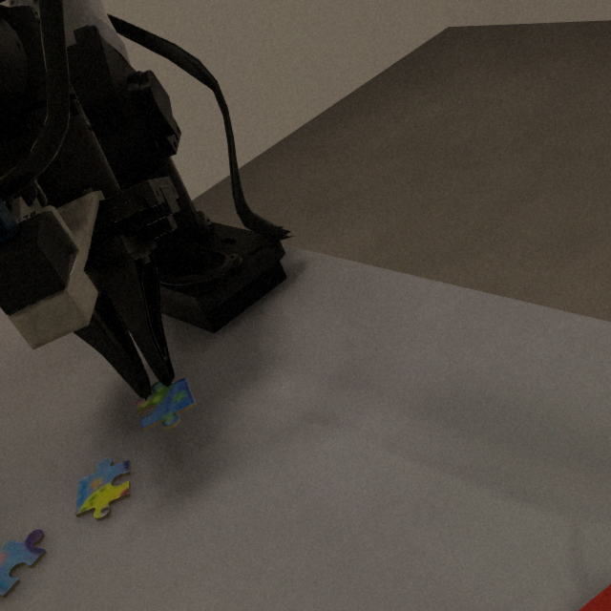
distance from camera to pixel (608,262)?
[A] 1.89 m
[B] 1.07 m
A
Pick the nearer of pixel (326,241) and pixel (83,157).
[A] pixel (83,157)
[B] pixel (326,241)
A
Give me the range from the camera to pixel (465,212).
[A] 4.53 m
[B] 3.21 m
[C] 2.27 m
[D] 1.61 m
C
